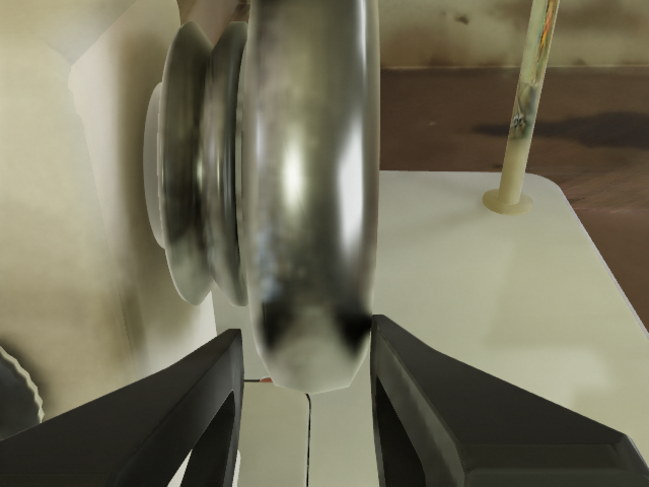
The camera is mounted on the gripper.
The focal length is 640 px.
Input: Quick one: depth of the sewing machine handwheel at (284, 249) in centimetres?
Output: 11.8cm.
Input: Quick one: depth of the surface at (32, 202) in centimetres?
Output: 12.6cm.
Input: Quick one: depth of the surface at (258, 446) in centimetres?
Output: 31.6cm.
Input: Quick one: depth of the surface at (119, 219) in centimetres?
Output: 13.6cm.
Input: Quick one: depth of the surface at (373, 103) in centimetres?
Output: 11.9cm.
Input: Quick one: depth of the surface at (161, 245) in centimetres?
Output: 16.5cm.
